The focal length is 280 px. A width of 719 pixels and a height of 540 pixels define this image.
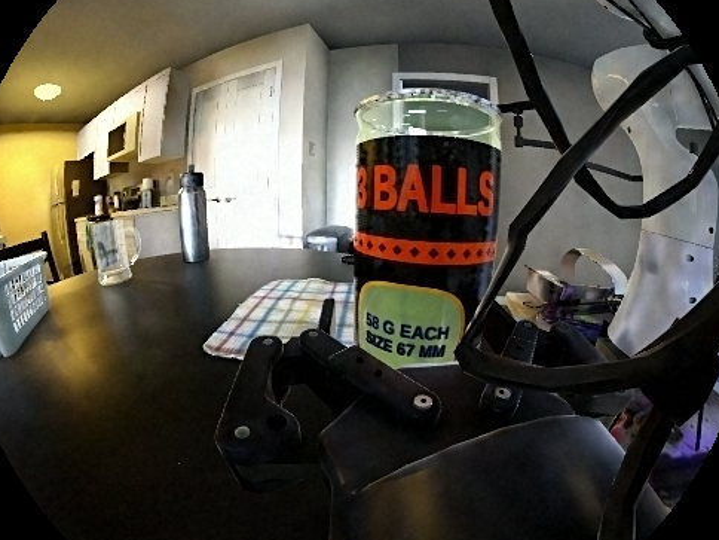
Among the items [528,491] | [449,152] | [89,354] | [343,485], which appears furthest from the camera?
[89,354]

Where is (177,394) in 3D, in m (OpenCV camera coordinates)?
(-0.173, 0.120, 0.204)

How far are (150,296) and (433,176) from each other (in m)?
0.55

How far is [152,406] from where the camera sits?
18.0 cm

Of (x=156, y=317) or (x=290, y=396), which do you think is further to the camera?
(x=156, y=317)

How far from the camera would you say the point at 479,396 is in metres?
0.08

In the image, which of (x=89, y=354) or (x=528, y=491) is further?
(x=89, y=354)

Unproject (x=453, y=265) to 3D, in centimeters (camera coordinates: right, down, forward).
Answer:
(3.8, -0.2, 10.6)

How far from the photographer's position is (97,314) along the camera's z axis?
0.33 meters

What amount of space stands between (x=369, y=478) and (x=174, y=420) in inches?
8.47

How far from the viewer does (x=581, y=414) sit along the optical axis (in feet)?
0.21

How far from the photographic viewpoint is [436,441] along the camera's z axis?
6.3cm

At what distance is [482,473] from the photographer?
1.21 inches

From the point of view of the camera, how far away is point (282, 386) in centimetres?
10.7

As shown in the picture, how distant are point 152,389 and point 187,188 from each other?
0.60 metres

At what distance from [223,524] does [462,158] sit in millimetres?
228

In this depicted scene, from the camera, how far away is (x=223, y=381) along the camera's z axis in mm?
236
